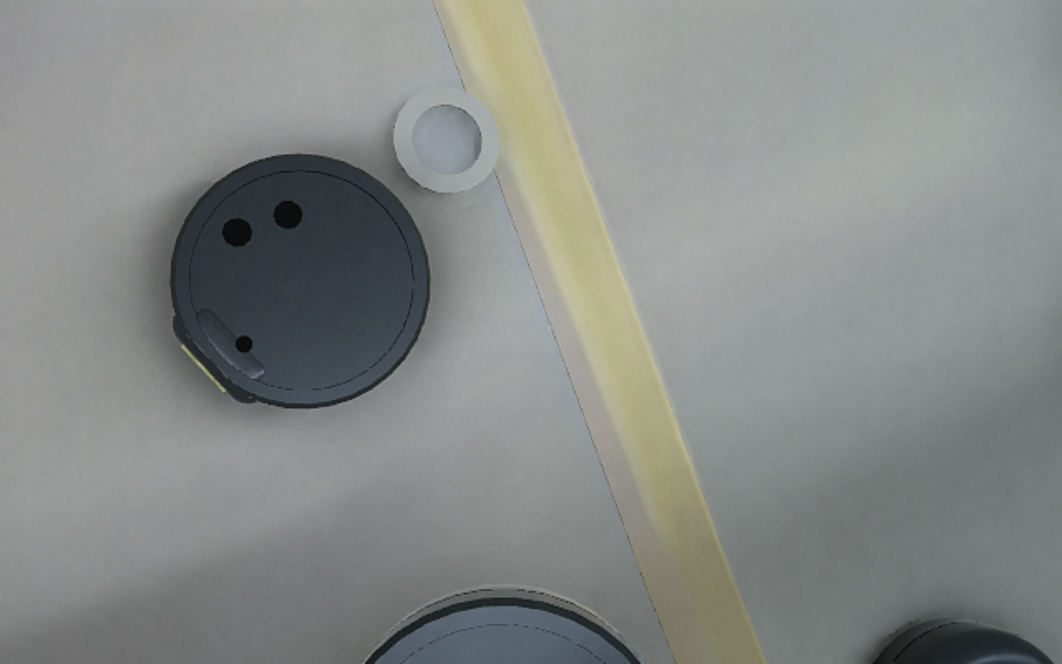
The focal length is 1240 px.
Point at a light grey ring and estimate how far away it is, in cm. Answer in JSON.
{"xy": [445, 185], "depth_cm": 15.9}
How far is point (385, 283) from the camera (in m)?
0.145
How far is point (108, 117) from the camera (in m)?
0.151
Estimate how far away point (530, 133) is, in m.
0.164
